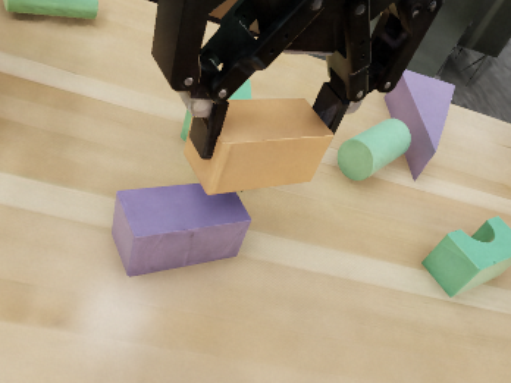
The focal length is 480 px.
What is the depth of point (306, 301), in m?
0.325
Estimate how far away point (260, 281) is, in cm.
32.3
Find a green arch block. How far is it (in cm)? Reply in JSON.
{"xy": [488, 257], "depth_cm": 36.5}
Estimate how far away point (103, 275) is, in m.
0.285
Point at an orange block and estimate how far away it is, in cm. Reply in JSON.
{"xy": [254, 138], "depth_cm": 25.5}
